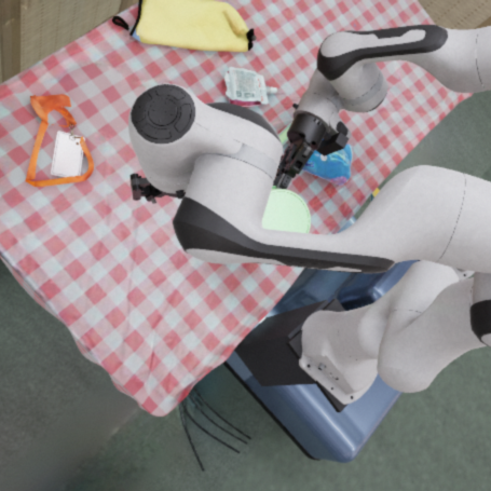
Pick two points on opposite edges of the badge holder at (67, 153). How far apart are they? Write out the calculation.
True size ≈ 5.6 cm
Endpoints: (54, 152), (82, 155)
Size in pixels = √((82 − 54)² + (155 − 152)²) = 28 px
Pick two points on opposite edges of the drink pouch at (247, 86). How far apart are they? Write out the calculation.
True size ≈ 8.6 cm
Endpoints: (247, 70), (247, 106)
Size in pixels = 106 − 70 = 36 px
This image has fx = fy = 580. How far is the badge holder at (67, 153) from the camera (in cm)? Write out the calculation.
Depth = focal length × true size / size in pixels = 580 × 5.6 / 28 = 116.0 cm
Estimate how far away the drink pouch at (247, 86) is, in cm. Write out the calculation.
Depth = focal length × true size / size in pixels = 580 × 8.6 / 36 = 138.6 cm
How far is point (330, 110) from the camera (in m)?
1.220
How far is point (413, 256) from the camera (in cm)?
66.4
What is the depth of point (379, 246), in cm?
64.3
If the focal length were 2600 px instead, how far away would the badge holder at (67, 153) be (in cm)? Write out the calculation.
Depth = focal length × true size / size in pixels = 2600 × 5.6 / 28 = 520.0 cm
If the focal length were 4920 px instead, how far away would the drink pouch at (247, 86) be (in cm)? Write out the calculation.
Depth = focal length × true size / size in pixels = 4920 × 8.6 / 36 = 1175.3 cm
